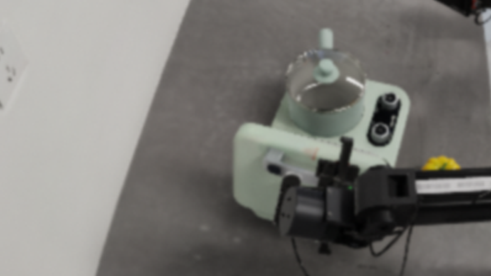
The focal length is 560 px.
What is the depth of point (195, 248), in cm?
100.5
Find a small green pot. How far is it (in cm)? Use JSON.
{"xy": [340, 118], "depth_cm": 106.0}
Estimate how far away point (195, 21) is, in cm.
139.8
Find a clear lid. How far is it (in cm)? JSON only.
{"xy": [340, 84], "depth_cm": 105.6}
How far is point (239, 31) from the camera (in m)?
1.37
